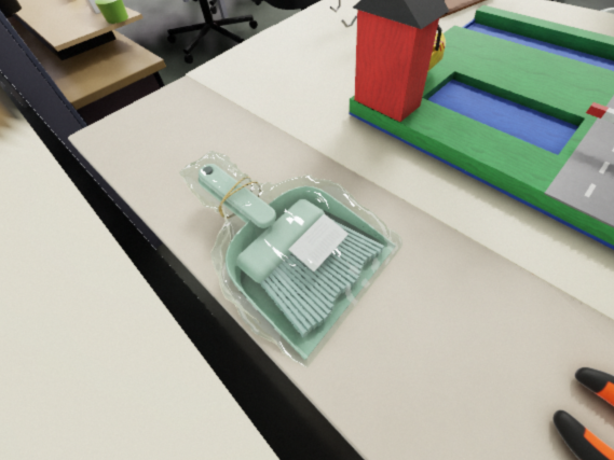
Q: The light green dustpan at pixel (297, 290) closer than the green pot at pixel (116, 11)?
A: Yes.
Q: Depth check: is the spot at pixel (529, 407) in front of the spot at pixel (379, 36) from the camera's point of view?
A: Yes.
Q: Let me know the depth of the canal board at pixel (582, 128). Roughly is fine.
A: About 35 cm.
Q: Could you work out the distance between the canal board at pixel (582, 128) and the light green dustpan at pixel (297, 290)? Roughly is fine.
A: About 36 cm.
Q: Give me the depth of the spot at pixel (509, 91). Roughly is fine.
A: About 40 cm.
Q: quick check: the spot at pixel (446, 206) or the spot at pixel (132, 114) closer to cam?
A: The spot at pixel (446, 206).
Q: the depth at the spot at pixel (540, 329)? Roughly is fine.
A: About 27 cm.
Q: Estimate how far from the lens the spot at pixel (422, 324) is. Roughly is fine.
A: About 28 cm.
